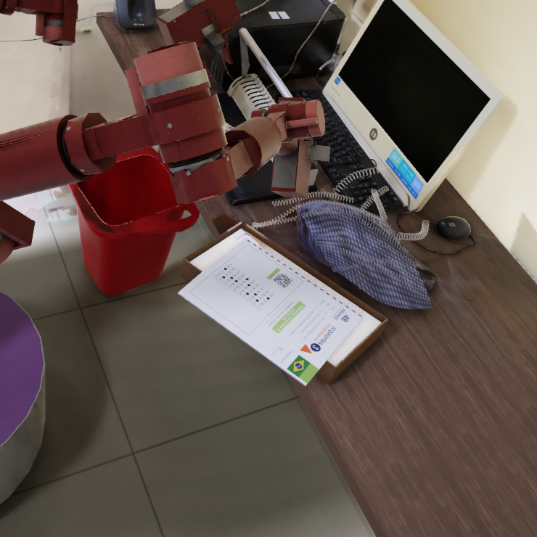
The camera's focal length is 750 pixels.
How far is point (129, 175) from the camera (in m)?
2.330
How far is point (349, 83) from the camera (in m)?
1.872
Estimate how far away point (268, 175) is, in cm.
165.4
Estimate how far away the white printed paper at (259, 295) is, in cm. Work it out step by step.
True size ≈ 27.4 cm
Endpoints: (214, 262), (335, 350)
Size in pixels = √((335 − 214)² + (350 − 262)²) = 150 px
Depth = focal length × true size ÷ size in pixels = 750 × 27.4 ÷ 150 = 137.0 cm
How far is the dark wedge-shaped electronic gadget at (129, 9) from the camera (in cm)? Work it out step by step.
True size ≈ 11.2 cm
Endpoints: (113, 9), (156, 9)
Size in pixels = 156 − 113 = 43 px
Depth = focal length × true size ÷ size in pixels = 750 × 11.2 ÷ 43 = 195.3 cm
